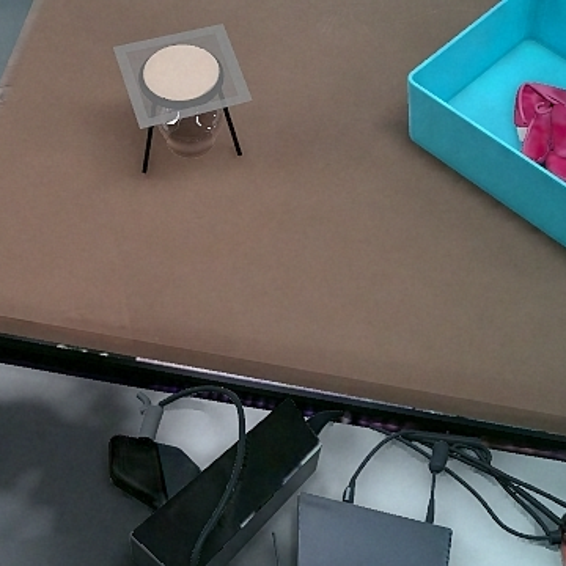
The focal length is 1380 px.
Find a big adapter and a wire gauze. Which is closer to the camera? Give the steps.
Big adapter: pixel (293, 458), depth: about 133.7 cm
Wire gauze: pixel (172, 60), depth: about 153.1 cm
Compare the depths: 133.7 < 153.1
Closer to the camera: big adapter
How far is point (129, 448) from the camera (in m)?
1.406
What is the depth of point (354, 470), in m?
1.386
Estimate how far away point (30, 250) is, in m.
1.551
